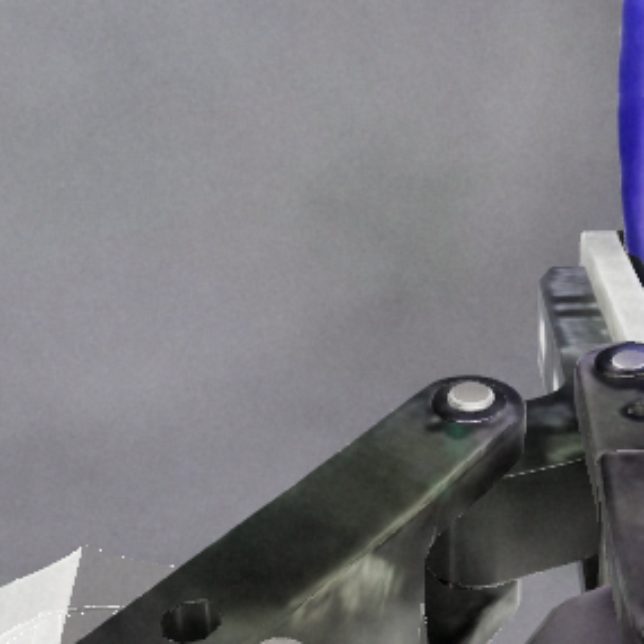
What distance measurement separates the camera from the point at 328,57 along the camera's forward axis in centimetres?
17.3

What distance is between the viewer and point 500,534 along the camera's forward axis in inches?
4.57

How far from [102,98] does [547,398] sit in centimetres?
8.8

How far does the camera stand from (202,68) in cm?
17.3

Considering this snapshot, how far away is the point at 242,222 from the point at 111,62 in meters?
0.034

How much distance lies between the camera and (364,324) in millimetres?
204

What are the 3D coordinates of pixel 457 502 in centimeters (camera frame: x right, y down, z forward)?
(1.3, 1.7, 10.7)

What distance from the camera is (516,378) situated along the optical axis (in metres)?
0.214

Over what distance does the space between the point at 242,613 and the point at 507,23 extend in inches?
4.44

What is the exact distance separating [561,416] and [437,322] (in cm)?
8.5

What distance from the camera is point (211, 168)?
0.600 feet

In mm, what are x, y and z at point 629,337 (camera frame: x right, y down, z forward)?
(36, 2, 128)

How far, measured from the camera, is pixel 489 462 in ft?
0.359

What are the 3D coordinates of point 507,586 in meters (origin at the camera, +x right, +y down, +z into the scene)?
(0.020, 0.028, 0.121)

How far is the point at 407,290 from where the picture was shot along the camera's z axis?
0.200 meters

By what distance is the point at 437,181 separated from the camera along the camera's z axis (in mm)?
188
